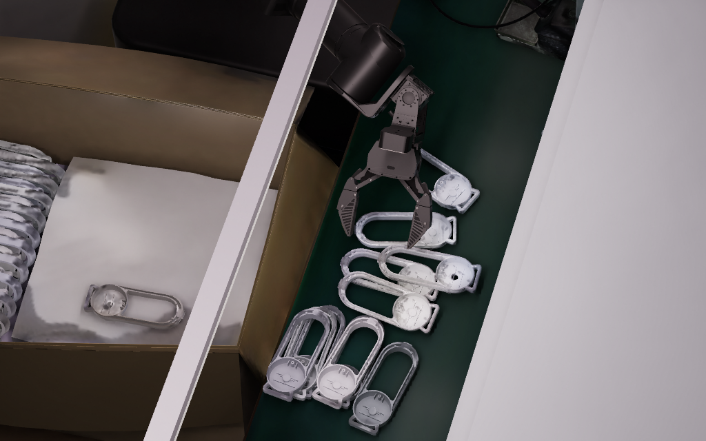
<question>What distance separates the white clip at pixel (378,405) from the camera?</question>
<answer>4.44 meters</answer>
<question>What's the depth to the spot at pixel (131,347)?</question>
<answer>4.46 meters</answer>
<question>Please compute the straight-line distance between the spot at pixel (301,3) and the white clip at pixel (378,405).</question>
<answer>0.67 meters</answer>
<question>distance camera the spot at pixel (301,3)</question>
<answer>4.52 meters</answer>
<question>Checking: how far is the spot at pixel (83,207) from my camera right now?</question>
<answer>4.81 meters</answer>
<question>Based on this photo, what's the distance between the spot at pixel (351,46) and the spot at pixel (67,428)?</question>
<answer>0.81 meters</answer>
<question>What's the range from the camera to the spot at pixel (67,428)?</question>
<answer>4.62 meters</answer>
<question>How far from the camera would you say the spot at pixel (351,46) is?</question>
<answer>4.44 meters</answer>
